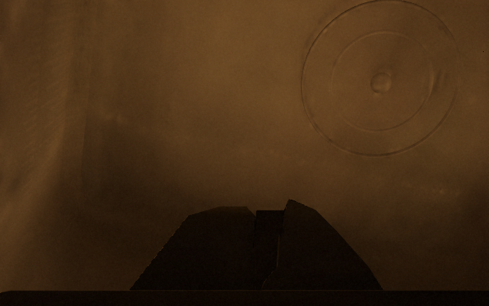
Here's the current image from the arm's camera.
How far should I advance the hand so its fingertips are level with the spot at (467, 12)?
0.104 metres.

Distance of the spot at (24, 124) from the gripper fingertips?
0.083 metres.

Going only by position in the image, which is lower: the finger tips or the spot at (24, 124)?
The finger tips.

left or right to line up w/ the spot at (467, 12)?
Right.

